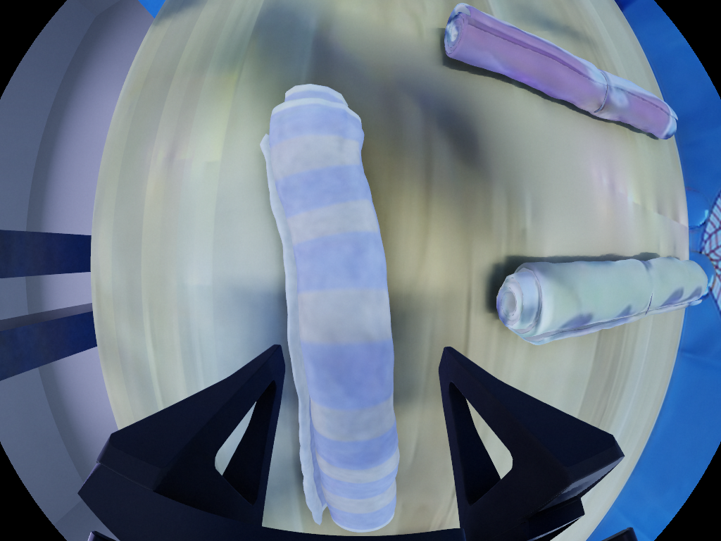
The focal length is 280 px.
<question>between the green patterned rolled towel seen at column 605, row 296 and pixel column 219, row 131 which is further from camera
Answer in a sentence.</question>
<answer>My answer is pixel column 219, row 131.</answer>
<question>Let me check the distance from the pink rolled towel seen at column 577, row 75 to the green patterned rolled towel seen at column 605, row 296. Tell me briefly.</question>
<answer>Roughly 5.8 in.</answer>
<question>Is the camera more than 2 in away from the pink rolled towel seen at column 577, row 75?</question>
<answer>yes</answer>
<question>Estimate the distance between the camera and pixel column 394, row 440. Answer in a sentence.</question>
<answer>Pixel column 394, row 440 sits about 4.8 in away.</answer>
<question>please estimate depth for pixel column 413, row 51
Answer in a sentence.</question>
<answer>It's about 5.6 in away.</answer>
